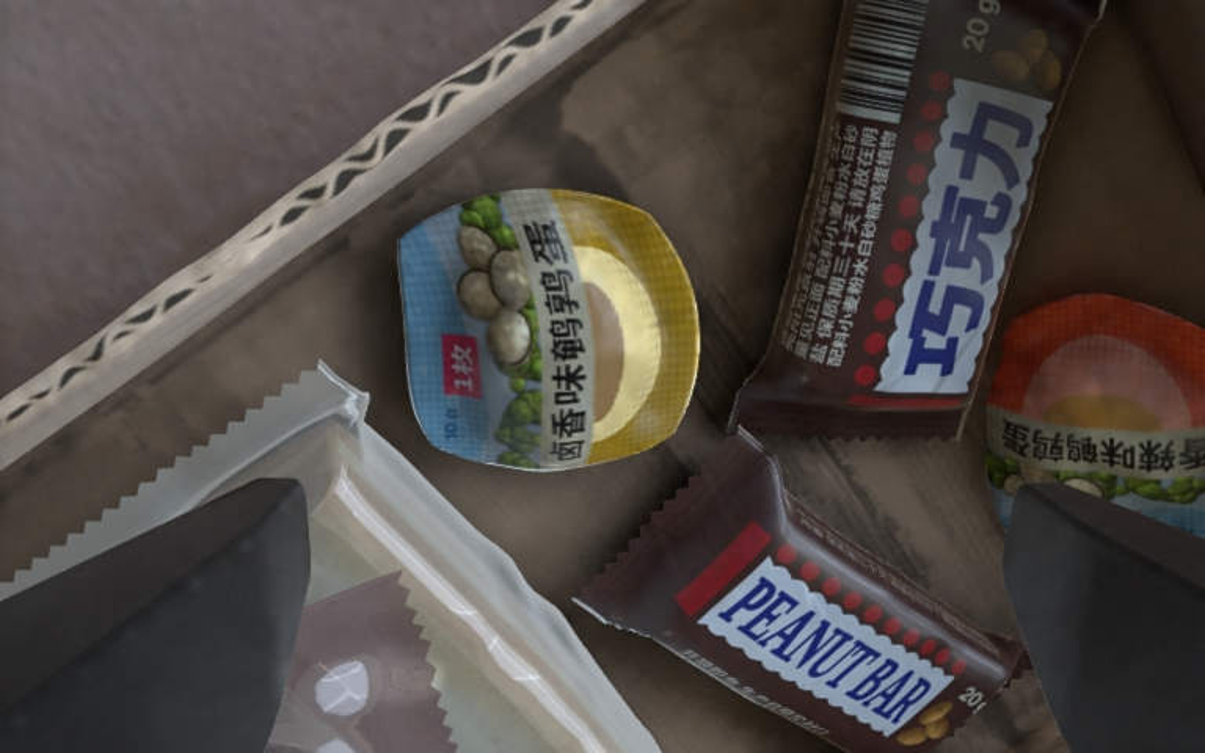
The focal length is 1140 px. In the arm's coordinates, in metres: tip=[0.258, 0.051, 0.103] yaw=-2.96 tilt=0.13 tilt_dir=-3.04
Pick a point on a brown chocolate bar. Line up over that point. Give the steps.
Brown chocolate bar: pixel (932, 212)
Going straight down, the gripper lands at: (581, 340)
Offset right in the picture ≈ 0.051 m
Offset up in the picture ≈ 0.016 m
Picture right, in the arm's axes = (cos(yaw), sin(yaw)) = (cos(-2.96), sin(-2.96)) = (-0.984, -0.181)
Picture up, in the arm's axes = (-sin(yaw), cos(yaw)) = (0.181, -0.984)
Move = offset right * picture right + offset up * picture up = 0.051 * (-0.984, -0.181) + 0.016 * (0.181, -0.984) = (-0.047, -0.025) m
New position = tip + move = (0.258, 0.051) + (-0.047, -0.025) = (0.211, 0.026) m
Distance to move = sqrt((-0.047)^2 + (-0.025)^2) = 0.053 m
Lined up already (within 0.02 m)? 0.053 >= 0.02, so no
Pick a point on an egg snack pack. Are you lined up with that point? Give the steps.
Egg snack pack: pixel (535, 306)
Going straight down, the gripper lands at: (581, 340)
Offset right in the picture ≈ -0.006 m
Offset up in the picture ≈ 0.004 m
Picture right, in the arm's axes = (cos(yaw), sin(yaw)) = (cos(-2.96), sin(-2.96)) = (-0.984, -0.181)
Picture up, in the arm's axes = (-sin(yaw), cos(yaw)) = (0.181, -0.984)
Move = offset right * picture right + offset up * picture up = -0.006 * (-0.984, -0.181) + 0.004 * (0.181, -0.984) = (0.007, -0.003) m
New position = tip + move = (0.258, 0.051) + (0.007, -0.003) = (0.265, 0.048) m
Distance to move = sqrt(0.007^2 + (-0.003)^2) = 0.008 m
Lined up (within 0.02 m)? 0.008 < 0.02, so yes
